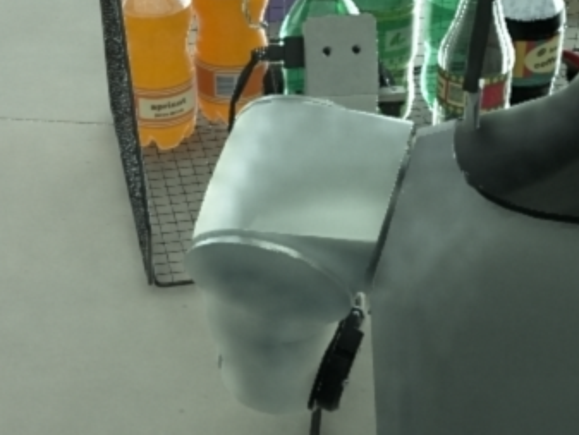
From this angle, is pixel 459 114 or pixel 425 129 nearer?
pixel 425 129

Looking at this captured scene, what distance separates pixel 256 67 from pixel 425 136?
0.57 metres

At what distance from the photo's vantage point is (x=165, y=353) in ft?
2.70

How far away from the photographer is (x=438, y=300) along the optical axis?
42.9 cm

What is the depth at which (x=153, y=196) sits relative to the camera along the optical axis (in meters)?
0.97

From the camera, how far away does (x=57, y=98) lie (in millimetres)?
1122

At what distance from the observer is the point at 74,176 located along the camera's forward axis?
100.9 centimetres

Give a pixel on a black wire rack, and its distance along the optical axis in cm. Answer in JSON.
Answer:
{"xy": [114, 43], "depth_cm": 92.2}

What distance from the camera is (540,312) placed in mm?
419

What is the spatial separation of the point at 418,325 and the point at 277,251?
6.1 centimetres

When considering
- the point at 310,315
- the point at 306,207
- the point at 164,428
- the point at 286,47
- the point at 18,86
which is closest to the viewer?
the point at 306,207

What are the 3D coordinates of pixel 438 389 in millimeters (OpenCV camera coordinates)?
(51, 59, 438)

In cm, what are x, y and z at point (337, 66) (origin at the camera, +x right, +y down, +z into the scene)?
(3.3, -10.3, 85.9)

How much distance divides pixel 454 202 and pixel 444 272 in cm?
2.4

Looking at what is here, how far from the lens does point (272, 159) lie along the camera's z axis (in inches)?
18.84

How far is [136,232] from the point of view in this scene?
94.0cm

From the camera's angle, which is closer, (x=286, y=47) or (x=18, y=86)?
(x=286, y=47)

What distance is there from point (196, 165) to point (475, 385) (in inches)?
23.64
